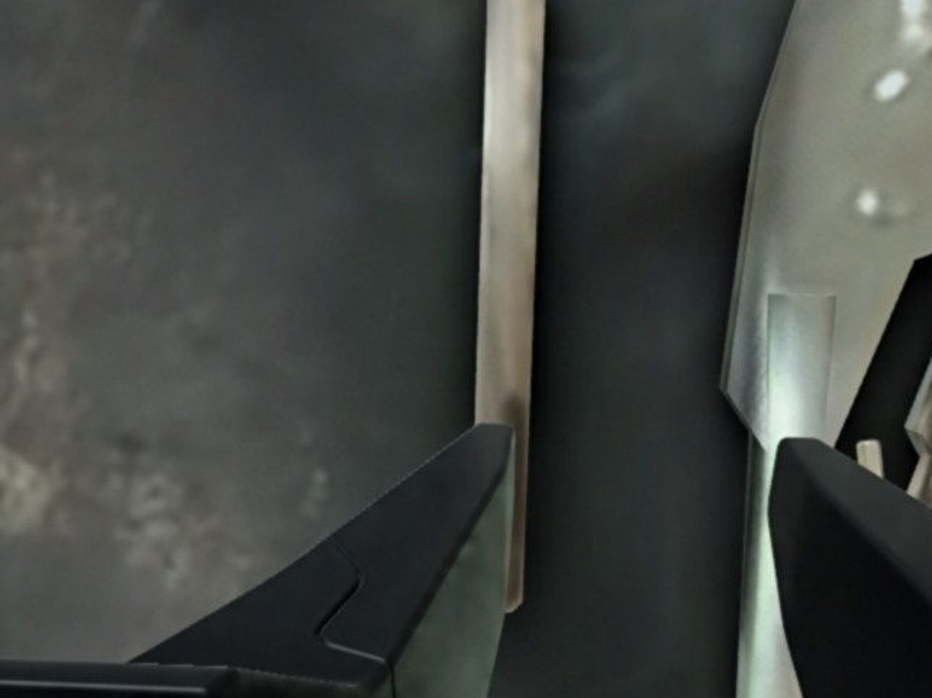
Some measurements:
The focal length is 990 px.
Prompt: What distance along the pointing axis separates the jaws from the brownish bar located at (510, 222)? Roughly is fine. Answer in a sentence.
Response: The approach depth from the fingertips to the brownish bar located at (510, 222) is about 7 centimeters.

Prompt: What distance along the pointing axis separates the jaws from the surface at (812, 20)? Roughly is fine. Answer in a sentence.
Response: The approach depth from the fingertips to the surface at (812, 20) is about 9 centimeters.

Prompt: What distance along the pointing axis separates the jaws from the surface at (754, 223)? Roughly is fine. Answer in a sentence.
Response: The approach depth from the fingertips to the surface at (754, 223) is about 8 centimeters.

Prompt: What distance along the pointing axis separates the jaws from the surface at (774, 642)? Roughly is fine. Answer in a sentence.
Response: The approach depth from the fingertips to the surface at (774, 642) is about 5 centimeters.

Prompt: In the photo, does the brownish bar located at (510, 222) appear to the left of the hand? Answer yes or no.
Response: yes

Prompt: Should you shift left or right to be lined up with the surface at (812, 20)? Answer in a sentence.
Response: Relative to the end effector, the surface at (812, 20) falls on the right.

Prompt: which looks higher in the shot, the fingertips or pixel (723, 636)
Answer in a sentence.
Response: In the shot, the fingertips appear higher than pixel (723, 636).

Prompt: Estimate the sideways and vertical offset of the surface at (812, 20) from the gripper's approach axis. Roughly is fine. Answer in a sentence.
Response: The sideways and vertical offset from the gripper's axis to the surface at (812, 20) is 3 centimeters to the right and 4 centimeters up.

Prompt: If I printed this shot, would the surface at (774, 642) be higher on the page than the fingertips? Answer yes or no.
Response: No.

